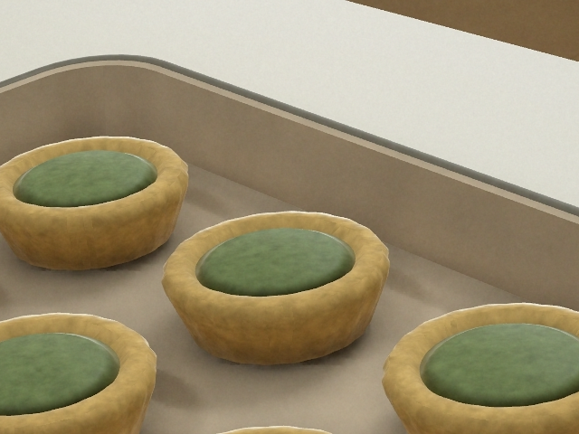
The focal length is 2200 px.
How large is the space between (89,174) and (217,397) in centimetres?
8.9

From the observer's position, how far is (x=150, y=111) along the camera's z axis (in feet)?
1.887

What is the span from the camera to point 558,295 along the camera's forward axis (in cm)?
47.3

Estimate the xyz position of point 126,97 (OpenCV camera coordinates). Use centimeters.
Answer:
(-4.3, -3.2, 58.0)

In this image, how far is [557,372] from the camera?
16.52 inches

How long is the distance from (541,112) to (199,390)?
0.541ft

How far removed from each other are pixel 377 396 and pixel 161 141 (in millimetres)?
143

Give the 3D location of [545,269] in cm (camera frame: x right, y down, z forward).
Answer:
(5.5, 1.1, 47.6)

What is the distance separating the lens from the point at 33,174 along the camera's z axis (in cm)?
52.8

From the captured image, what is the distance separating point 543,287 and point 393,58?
0.550 ft

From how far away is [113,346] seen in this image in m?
0.448

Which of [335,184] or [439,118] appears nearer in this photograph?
[335,184]

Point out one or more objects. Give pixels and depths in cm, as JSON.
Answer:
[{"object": "green tart", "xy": [48, 207], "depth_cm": 51.0}]

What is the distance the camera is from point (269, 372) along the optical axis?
464 mm

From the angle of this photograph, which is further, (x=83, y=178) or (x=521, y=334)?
(x=83, y=178)

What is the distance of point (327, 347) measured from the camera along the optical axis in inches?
18.32

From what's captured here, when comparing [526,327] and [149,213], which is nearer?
[526,327]

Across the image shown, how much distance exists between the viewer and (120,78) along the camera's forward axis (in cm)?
58.0
